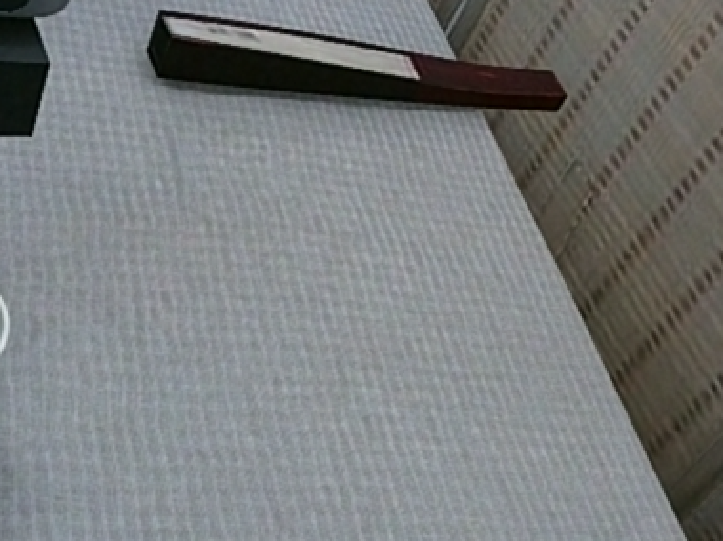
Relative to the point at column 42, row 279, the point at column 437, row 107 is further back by 248 mm.
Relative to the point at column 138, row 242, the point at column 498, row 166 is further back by 184 mm.
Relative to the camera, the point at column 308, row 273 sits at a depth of 722 mm.
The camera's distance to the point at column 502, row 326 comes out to 757 mm.
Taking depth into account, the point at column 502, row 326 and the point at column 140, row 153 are 242 mm apart.
